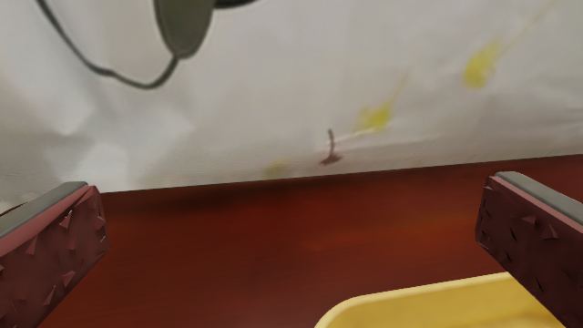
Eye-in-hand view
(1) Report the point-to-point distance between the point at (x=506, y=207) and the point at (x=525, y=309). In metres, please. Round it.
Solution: I get 0.26 m.
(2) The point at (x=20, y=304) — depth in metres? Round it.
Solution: Approximately 0.05 m.
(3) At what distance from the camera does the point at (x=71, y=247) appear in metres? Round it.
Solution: Roughly 0.06 m.
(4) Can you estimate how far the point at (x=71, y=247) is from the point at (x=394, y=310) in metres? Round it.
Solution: Straight line: 0.21 m.
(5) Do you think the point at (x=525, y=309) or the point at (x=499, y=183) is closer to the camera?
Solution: The point at (x=499, y=183) is nearer the lens.
